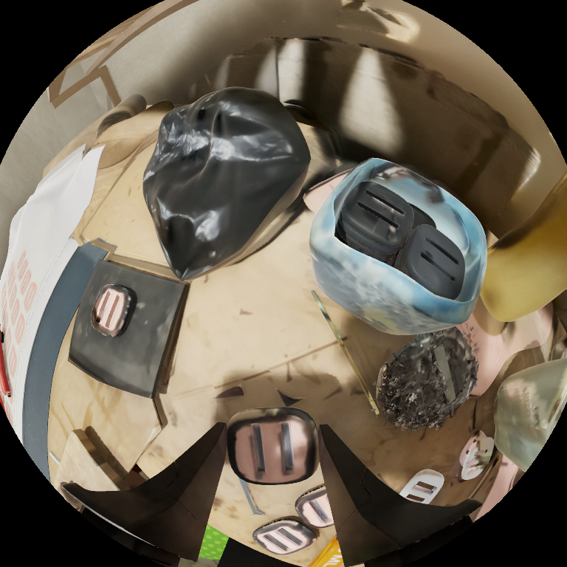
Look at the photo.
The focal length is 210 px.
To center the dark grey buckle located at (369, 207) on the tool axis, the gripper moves 5.8 cm to the right and 11.1 cm up.
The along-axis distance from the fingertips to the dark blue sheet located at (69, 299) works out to 7.2 cm.
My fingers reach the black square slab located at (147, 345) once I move 9.7 cm to the left, 1.7 cm up and 5.1 cm forward.
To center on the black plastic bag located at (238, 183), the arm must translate left.
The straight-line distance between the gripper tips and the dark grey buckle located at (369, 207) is 13.4 cm.
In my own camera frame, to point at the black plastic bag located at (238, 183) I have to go up.
